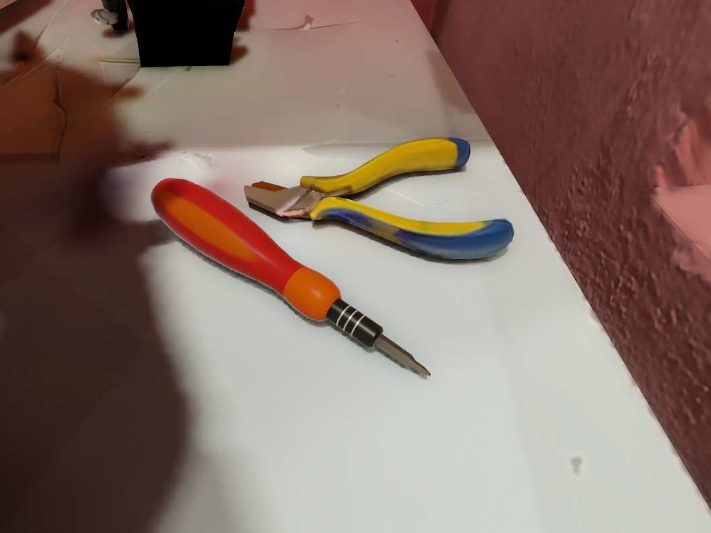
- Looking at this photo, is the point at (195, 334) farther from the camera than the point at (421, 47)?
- no
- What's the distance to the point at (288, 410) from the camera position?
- I'd estimate 134 millimeters.
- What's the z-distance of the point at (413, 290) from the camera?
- It's roughly 167 millimeters from the lens.
